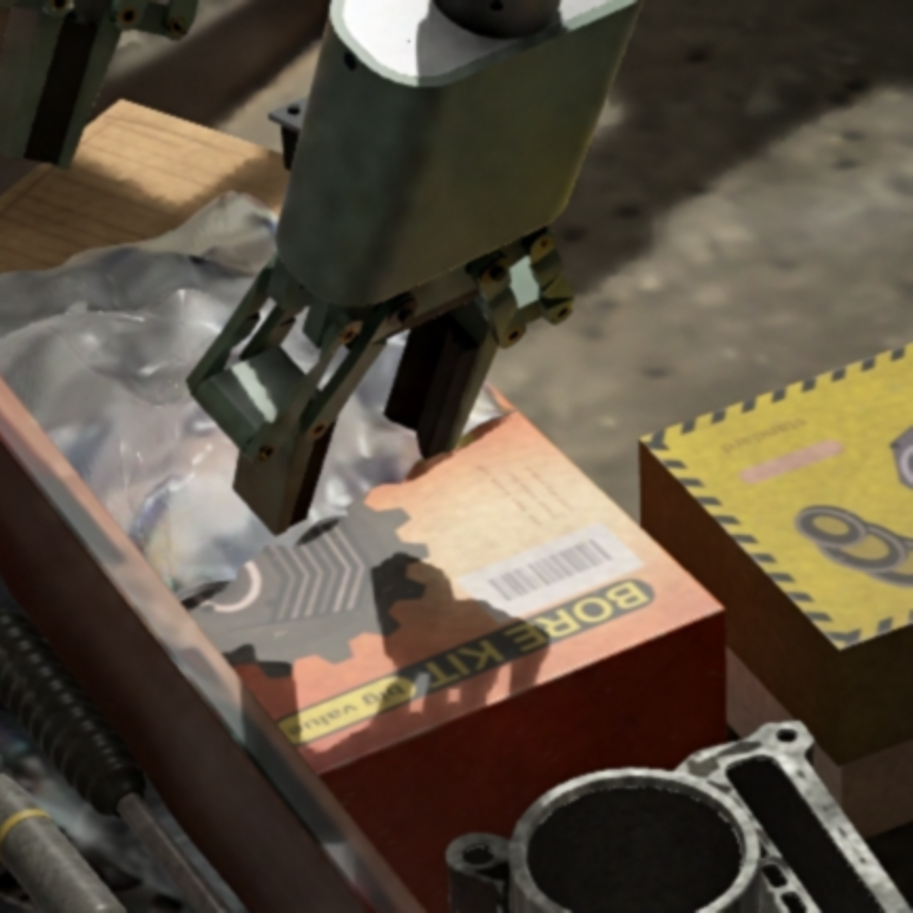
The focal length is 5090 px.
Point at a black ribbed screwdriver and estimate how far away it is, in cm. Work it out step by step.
Position in the image: (28, 660)
Opposite edges: (76, 790), (128, 748)
Size in pixels = sqrt((128 - 76)^2 + (790 - 748)^2) = 67 px
True size: about 1.9 cm
Distance from the camera = focal length * true size / size in pixels = 5090 * 1.9 / 67 = 144.3 cm
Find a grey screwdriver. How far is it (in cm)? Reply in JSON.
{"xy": [39, 861], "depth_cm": 143.5}
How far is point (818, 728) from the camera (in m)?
1.552
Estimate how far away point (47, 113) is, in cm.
170.8
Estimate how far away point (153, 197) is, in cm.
175.5
